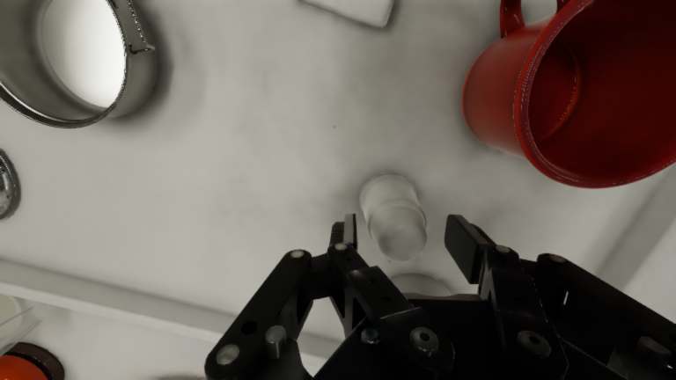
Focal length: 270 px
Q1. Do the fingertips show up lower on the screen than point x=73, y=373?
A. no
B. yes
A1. A

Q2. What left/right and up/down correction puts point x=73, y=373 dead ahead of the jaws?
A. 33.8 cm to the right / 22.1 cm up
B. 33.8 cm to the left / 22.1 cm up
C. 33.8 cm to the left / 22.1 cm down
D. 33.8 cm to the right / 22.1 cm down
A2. C

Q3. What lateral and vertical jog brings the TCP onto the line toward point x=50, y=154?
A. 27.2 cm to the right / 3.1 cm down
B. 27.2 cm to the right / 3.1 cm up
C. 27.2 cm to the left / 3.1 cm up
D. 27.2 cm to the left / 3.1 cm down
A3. C

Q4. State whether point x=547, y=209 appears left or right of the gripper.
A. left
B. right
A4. B

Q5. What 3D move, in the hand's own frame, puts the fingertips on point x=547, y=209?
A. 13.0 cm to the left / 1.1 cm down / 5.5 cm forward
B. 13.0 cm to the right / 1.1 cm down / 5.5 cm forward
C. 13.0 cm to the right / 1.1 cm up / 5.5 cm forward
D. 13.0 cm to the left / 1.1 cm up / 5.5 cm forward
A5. B

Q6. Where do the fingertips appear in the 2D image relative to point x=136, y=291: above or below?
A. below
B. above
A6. B

